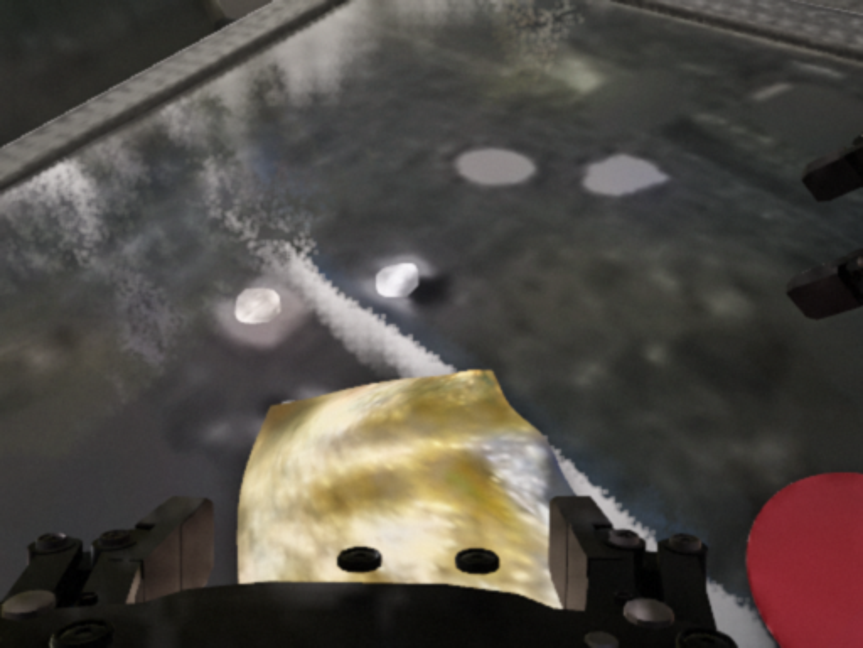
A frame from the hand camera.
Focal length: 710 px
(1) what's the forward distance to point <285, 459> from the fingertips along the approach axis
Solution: 15 centimeters.
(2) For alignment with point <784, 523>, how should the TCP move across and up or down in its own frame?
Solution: 15 centimeters to the right; 4 centimeters down.
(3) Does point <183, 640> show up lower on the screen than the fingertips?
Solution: Yes.
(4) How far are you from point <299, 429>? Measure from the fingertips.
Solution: 17 centimeters.
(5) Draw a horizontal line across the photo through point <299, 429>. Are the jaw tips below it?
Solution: Yes.
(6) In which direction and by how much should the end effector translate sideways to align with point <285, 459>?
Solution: 5 centimeters to the left.
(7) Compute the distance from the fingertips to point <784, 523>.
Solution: 19 centimeters.
